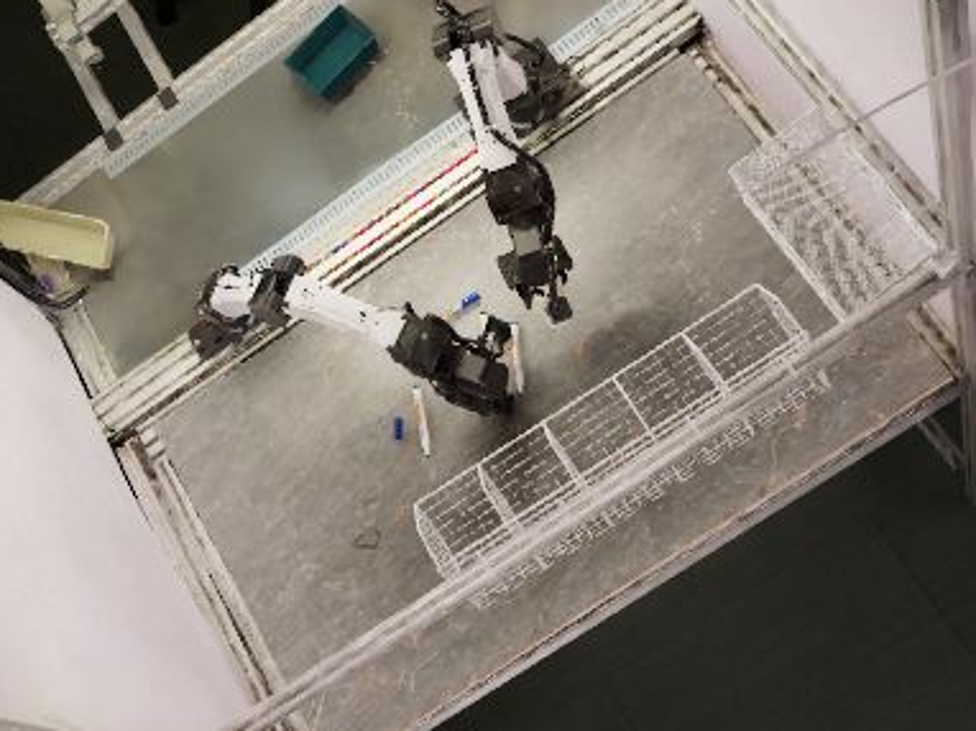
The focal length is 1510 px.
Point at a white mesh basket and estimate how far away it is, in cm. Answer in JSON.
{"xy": [869, 172], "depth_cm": 191.8}
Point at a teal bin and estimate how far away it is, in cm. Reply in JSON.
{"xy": [330, 49], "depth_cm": 276.3}
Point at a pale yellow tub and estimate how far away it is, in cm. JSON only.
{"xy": [88, 233], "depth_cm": 286.2}
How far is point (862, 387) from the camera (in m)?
2.21
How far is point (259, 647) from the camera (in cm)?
249.9
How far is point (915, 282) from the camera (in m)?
1.84
